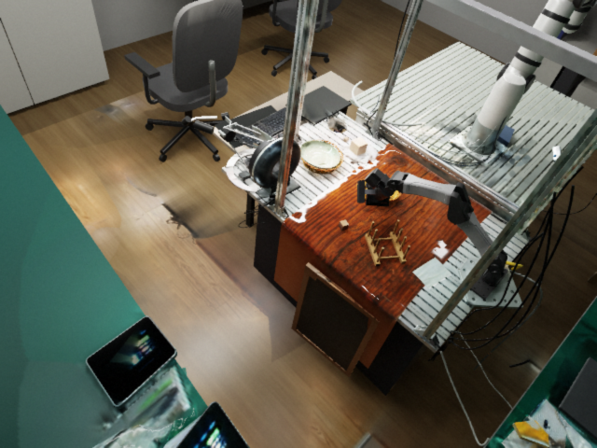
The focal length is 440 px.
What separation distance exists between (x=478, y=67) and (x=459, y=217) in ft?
5.489

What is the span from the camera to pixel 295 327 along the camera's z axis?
7.320 ft

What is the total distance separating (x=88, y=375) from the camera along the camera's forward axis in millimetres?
1358

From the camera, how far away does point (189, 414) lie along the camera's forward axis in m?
1.320

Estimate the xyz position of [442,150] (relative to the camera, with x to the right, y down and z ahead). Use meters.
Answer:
(0.723, -0.368, 2.202)

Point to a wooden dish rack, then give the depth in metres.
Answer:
(367, 239), 1.836 metres

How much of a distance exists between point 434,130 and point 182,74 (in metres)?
1.445

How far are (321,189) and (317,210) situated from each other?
132 mm

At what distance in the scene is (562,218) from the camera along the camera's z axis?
317.2 cm

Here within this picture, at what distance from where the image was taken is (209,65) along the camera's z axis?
2580 mm

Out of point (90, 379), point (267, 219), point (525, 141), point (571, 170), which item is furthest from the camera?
point (525, 141)

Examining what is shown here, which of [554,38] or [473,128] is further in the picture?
[473,128]

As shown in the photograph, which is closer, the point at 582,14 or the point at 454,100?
the point at 582,14

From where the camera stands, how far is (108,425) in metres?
1.275

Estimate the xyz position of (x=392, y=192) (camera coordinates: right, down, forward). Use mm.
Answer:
(360, -120, 1687)

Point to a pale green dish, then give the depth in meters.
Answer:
(330,159), 2.131 meters

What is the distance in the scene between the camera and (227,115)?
6.551ft

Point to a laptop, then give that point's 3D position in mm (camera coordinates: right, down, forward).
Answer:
(321, 106), at (126, -646, 2421)

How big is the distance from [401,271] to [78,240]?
4.149 feet

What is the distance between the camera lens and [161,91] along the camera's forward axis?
2.779 metres
